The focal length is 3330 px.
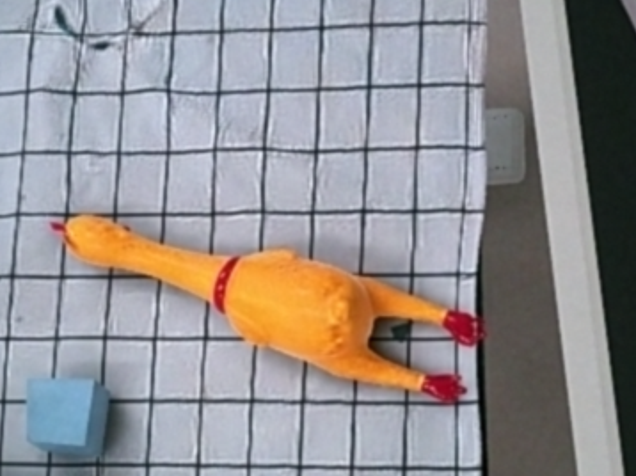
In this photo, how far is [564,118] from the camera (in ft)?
4.306

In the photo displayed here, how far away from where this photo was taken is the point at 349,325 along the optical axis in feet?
7.776

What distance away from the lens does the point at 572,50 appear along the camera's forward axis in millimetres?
1373

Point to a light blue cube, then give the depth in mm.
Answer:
(61, 407), 2413 mm

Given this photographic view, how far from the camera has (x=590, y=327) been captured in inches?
50.75

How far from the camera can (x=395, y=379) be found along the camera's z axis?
7.869ft

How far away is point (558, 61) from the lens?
131.9 cm

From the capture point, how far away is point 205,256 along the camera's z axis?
2.434 m

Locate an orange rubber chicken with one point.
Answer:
(260, 283)

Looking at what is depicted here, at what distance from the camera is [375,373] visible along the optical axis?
2401mm
